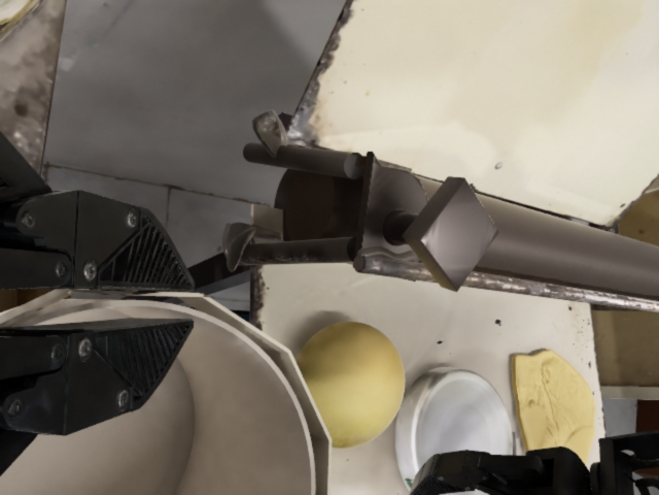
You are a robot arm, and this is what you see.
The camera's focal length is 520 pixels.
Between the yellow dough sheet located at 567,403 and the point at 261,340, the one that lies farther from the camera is the yellow dough sheet located at 567,403.
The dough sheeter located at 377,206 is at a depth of 377 millimetres.
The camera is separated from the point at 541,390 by 736 millimetres.
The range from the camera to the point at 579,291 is 522 millimetres.
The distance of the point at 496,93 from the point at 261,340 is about 469 millimetres.
